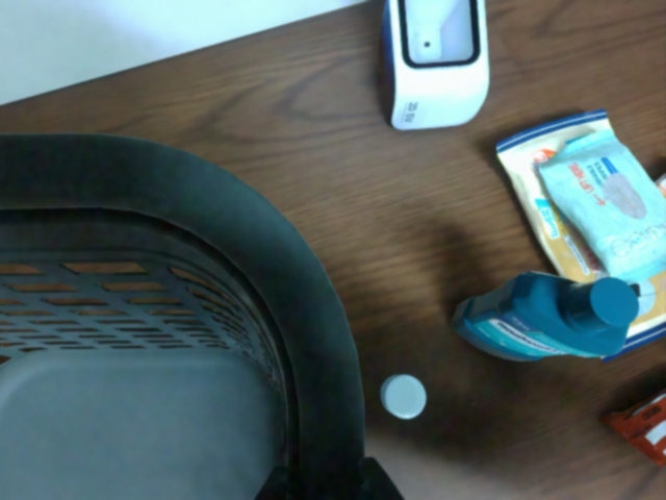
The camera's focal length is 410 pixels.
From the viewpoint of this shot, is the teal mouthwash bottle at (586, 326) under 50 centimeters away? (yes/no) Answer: Yes.
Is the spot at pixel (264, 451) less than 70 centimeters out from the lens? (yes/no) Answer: Yes.
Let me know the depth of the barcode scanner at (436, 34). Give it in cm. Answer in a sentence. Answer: It's about 41.1 centimeters away.
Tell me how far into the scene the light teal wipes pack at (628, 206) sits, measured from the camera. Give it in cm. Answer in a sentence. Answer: The depth is 34.3 centimeters.
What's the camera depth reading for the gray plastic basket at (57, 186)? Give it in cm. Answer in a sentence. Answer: I'd estimate 9.9 centimeters.
